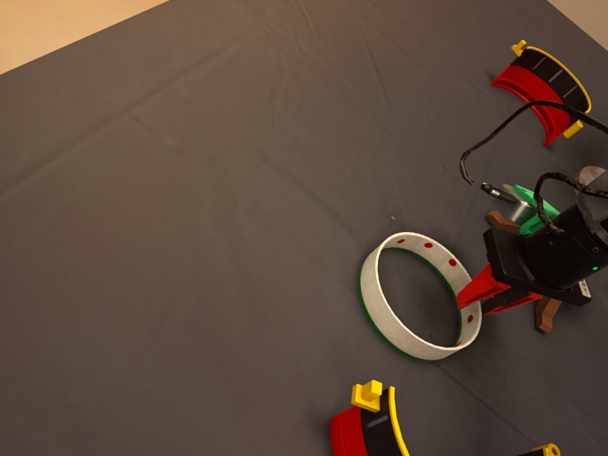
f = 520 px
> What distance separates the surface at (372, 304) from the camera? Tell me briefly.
Roughly 489 mm.
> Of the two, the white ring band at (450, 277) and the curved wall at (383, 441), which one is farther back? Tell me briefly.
The white ring band, by depth.
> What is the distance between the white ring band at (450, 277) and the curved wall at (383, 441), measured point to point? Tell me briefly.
That's roughly 254 mm.
